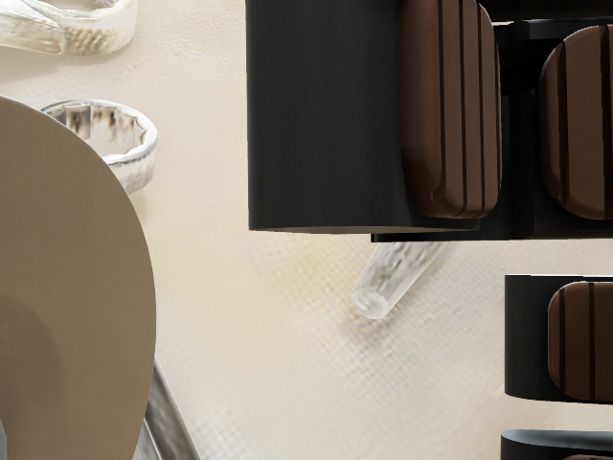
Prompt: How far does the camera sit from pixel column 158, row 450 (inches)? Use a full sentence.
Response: The distance from the camera to pixel column 158, row 450 is 5.2 in.

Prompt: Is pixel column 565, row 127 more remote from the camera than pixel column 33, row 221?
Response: no

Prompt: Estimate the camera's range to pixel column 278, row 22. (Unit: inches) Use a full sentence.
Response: The estimated depth of pixel column 278, row 22 from the camera is 1.8 in.

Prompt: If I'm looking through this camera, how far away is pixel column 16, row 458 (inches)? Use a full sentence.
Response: The image puts pixel column 16, row 458 at a depth of 4.0 in.

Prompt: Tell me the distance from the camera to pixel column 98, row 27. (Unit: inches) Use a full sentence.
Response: The image puts pixel column 98, row 27 at a depth of 8.6 in.

